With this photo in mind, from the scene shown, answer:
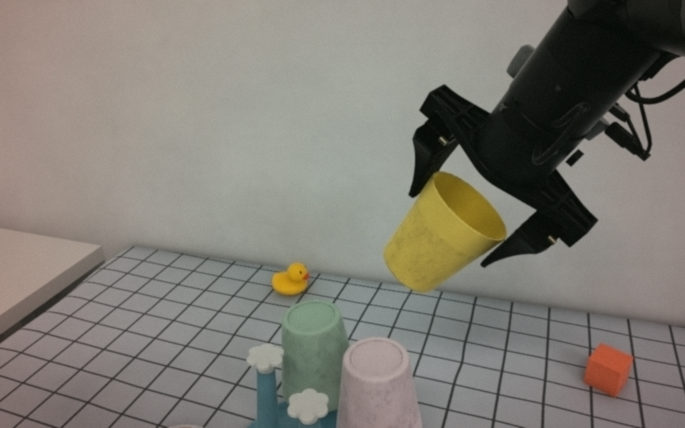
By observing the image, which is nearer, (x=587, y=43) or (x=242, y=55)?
(x=587, y=43)

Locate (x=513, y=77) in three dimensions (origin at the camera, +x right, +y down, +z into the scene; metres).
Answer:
(0.132, -0.106, 0.425)

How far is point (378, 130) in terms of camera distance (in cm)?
71.3

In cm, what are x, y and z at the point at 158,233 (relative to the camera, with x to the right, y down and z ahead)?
(-30.2, 3.1, 90.3)

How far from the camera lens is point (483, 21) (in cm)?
62.0

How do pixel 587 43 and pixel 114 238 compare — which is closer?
pixel 587 43

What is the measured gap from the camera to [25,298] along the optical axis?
814 millimetres

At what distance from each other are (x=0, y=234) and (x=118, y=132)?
353 mm

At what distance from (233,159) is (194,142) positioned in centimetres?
6.4

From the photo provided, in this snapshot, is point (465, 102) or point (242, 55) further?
point (242, 55)

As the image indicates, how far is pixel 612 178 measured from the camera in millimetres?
651

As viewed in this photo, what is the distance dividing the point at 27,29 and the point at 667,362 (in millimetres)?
966

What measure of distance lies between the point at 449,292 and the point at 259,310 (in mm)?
269

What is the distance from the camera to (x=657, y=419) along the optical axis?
56.5 cm

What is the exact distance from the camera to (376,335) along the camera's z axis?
698mm

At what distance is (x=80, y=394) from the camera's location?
0.617 meters

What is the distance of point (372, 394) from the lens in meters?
0.436
